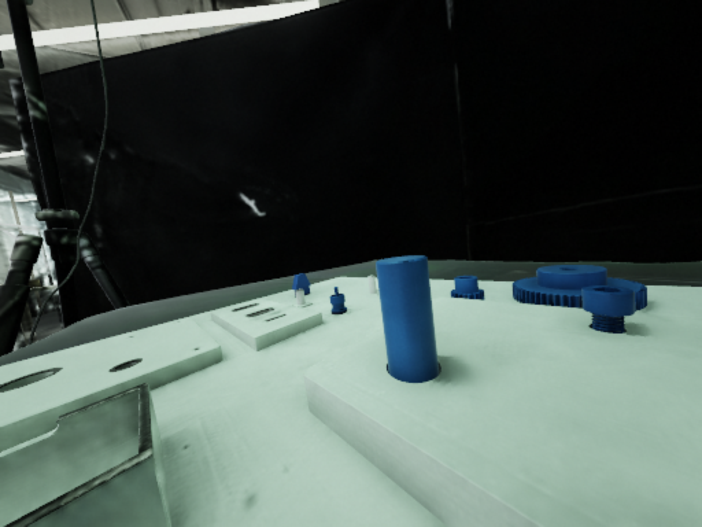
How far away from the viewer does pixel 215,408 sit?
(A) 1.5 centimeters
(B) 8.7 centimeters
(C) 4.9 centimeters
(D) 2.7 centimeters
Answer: B
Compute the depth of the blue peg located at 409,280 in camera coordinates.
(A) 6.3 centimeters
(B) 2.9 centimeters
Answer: A
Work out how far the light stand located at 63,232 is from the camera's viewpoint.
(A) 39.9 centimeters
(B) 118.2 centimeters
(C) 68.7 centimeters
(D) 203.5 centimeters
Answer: A
